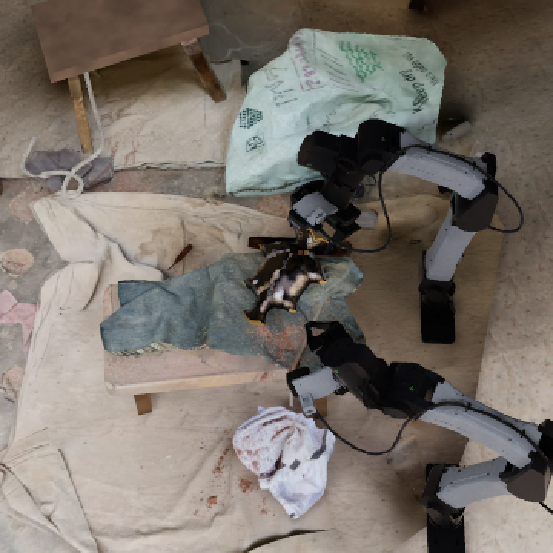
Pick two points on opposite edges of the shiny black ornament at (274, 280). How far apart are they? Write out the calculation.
True span ≈ 19.5 cm
Endpoints: (242, 313), (316, 239)
Span in pixels = √((316 − 242)² + (313 − 239)²) = 105 px
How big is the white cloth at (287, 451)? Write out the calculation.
True span ≈ 19.3 cm
Endpoints: (253, 417), (324, 488)
Span in pixels = √((324 − 253)² + (488 − 417)²) = 100 px
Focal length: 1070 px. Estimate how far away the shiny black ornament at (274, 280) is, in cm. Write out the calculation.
Distance from the camera = focal length × true span ÷ span in pixels = 1070 × 19.5 ÷ 105 = 198.7 cm
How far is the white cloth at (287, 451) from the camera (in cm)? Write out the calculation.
Distance from the camera = focal length × true span ÷ span in pixels = 1070 × 19.3 ÷ 100 = 206.5 cm
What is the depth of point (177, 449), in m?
2.16
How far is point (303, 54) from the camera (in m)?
2.48
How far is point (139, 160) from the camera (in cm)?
254.5
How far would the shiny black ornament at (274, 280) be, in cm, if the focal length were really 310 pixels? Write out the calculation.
Distance from the camera = focal length × true span ÷ span in pixels = 310 × 19.5 ÷ 105 = 57.6 cm
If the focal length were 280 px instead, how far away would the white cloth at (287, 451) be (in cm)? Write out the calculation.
Distance from the camera = focal length × true span ÷ span in pixels = 280 × 19.3 ÷ 100 = 54.0 cm
